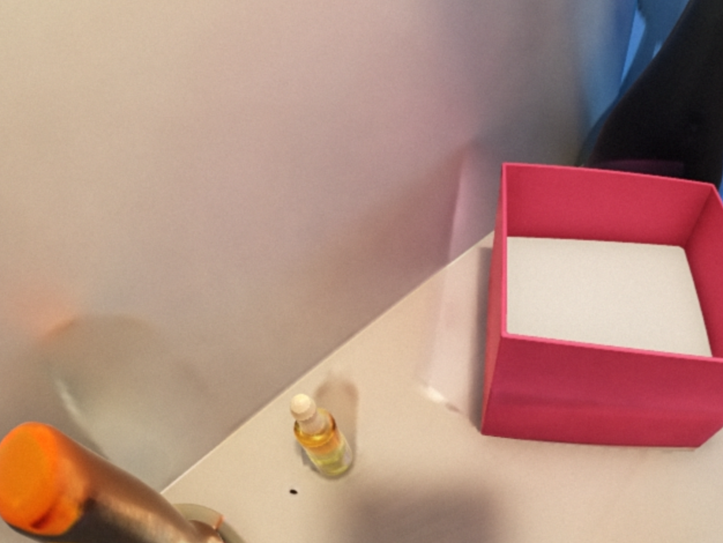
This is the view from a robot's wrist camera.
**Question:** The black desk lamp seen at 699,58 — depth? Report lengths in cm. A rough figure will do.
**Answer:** Around 14cm.

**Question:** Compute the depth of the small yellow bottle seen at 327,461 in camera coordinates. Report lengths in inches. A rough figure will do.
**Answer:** Around 6in.

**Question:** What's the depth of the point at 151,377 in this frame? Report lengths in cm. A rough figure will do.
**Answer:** Around 14cm.

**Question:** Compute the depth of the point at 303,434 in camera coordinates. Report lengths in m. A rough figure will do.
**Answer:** Around 0.14m.

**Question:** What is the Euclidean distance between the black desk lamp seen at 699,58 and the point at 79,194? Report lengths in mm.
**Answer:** Around 247mm.

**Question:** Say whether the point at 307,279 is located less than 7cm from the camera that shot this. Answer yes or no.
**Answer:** No.

